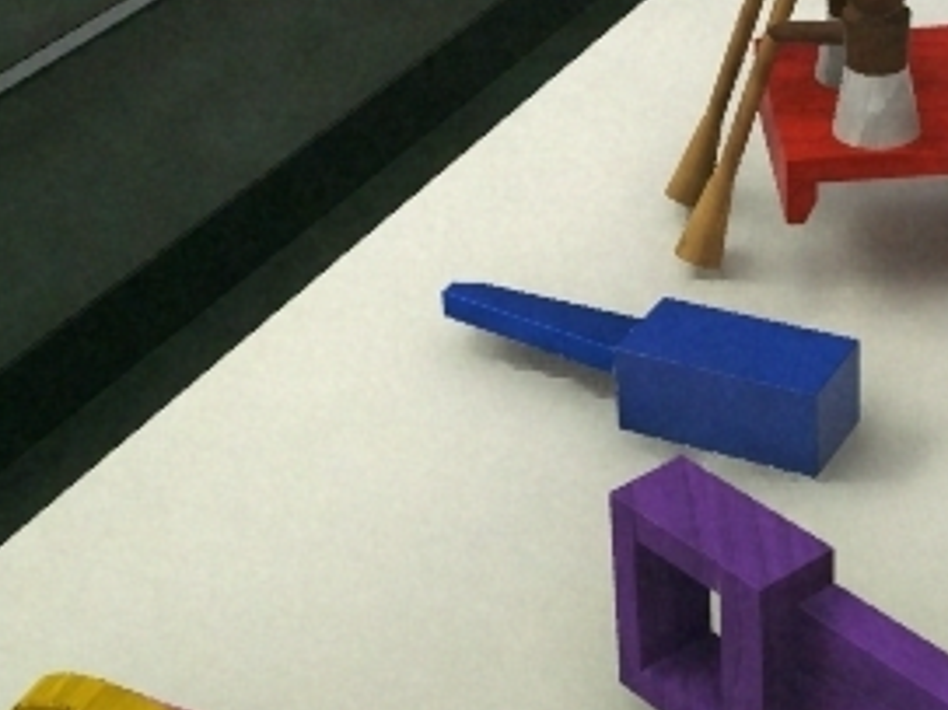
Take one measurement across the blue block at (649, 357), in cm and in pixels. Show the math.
True size ≈ 1.8 cm
Edge pixels: (633, 433), (663, 297)
Size in pixels = sqrt((663 - 633)^2 + (433 - 297)^2) = 139 px
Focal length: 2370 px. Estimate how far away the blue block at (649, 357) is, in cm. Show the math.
Depth = focal length * true size / size in pixels = 2370 * 1.8 / 139 = 30.7 cm
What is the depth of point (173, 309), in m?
0.346
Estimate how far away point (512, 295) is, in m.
0.312
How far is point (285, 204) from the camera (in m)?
0.368
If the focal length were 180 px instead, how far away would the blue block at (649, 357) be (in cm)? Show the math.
Depth = focal length * true size / size in pixels = 180 * 1.8 / 139 = 2.3 cm
